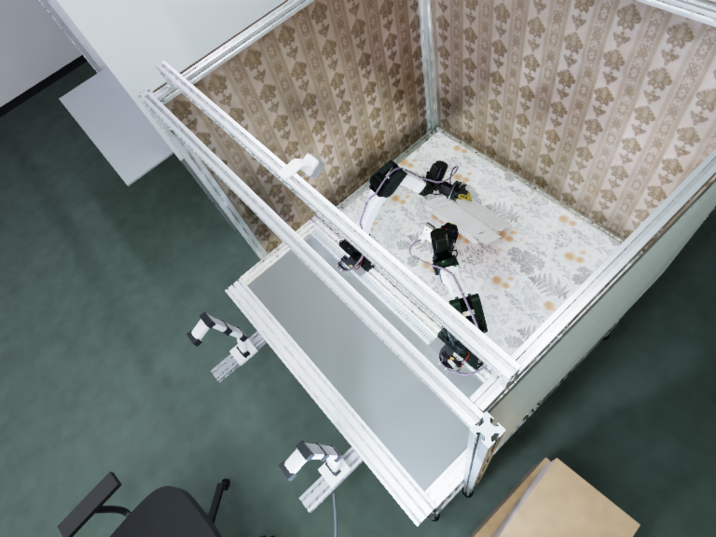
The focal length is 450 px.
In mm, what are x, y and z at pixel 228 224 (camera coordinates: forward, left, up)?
(3283, 936, 321)

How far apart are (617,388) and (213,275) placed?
2486mm

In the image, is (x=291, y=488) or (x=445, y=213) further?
(x=291, y=488)

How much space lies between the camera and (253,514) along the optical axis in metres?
2.311

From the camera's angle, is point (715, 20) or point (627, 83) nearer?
point (715, 20)

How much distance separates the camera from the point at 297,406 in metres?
2.535

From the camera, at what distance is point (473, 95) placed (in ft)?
6.444

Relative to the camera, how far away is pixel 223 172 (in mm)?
1114

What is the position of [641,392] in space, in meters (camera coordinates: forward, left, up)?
(2.238, -1.403, -0.615)

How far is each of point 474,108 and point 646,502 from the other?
6.292ft

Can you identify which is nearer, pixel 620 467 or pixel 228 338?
pixel 620 467

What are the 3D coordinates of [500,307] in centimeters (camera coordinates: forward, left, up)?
(177.5, -55.7, -15.2)

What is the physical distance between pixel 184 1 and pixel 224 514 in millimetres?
2525

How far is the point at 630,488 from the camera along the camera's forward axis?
2059 mm

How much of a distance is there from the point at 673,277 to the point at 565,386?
2.899ft

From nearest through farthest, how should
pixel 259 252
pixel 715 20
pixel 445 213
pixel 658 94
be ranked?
pixel 715 20 < pixel 658 94 < pixel 445 213 < pixel 259 252

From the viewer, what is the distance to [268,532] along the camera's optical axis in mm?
2255

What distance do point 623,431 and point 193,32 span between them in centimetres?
284.4

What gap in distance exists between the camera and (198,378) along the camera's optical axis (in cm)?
273.5

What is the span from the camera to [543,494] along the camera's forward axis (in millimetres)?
1455

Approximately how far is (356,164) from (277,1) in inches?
41.31

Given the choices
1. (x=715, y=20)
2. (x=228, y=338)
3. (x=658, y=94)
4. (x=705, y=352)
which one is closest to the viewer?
(x=715, y=20)

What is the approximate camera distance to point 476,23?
166.8 centimetres
